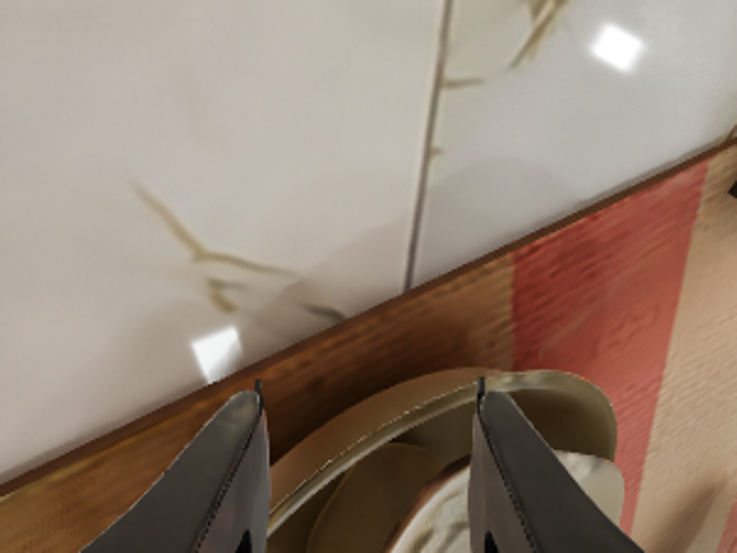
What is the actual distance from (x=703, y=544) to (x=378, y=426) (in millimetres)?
400

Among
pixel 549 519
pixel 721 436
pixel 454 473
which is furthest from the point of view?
pixel 721 436

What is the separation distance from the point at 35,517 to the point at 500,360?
15.4 centimetres

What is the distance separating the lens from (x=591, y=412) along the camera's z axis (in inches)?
11.30

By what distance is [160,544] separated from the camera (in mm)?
82

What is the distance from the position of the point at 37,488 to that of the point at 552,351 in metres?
0.18

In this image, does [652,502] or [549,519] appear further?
[652,502]

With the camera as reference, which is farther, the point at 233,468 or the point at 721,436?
the point at 721,436

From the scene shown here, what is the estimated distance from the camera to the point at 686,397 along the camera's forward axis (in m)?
0.41

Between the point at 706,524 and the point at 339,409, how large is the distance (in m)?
0.35

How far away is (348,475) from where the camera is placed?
0.29m

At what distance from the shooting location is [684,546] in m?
0.53

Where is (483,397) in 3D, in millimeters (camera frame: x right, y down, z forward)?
(15, 16, 116)

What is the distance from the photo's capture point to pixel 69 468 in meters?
0.22

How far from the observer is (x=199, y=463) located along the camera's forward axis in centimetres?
9.8

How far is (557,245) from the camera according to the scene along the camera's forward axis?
0.912 ft

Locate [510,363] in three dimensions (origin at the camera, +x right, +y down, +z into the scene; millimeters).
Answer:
(50, 30, 306)

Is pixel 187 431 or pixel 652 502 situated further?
pixel 652 502

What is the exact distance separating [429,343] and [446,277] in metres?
0.03

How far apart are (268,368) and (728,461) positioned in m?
0.34

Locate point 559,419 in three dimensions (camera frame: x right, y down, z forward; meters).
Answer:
(0.066, 0.049, 0.305)

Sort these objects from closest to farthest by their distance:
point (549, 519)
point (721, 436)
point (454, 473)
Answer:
point (549, 519), point (454, 473), point (721, 436)

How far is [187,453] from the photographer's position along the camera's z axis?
0.10 metres
